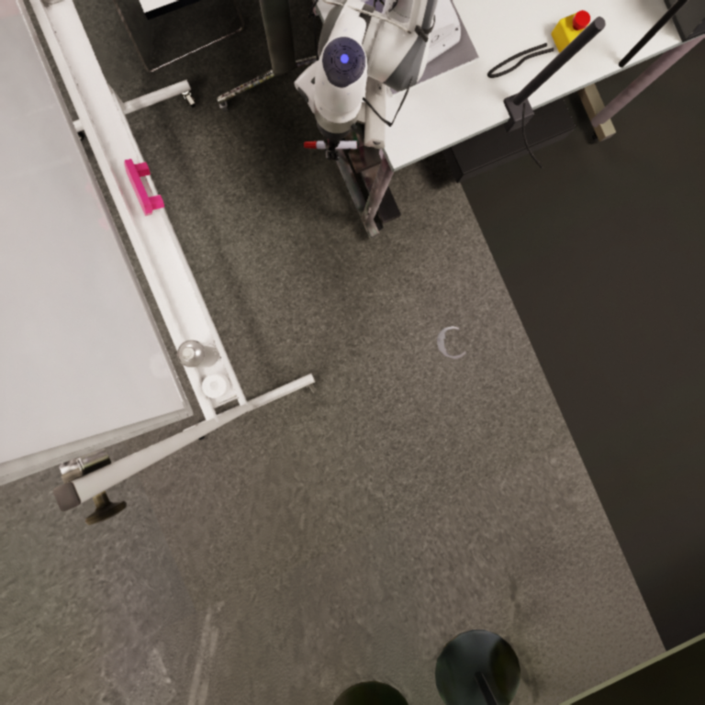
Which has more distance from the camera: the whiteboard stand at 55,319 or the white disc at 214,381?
white disc
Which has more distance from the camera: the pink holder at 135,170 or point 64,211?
pink holder at 135,170
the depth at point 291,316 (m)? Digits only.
1.96
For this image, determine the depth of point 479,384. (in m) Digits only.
1.98
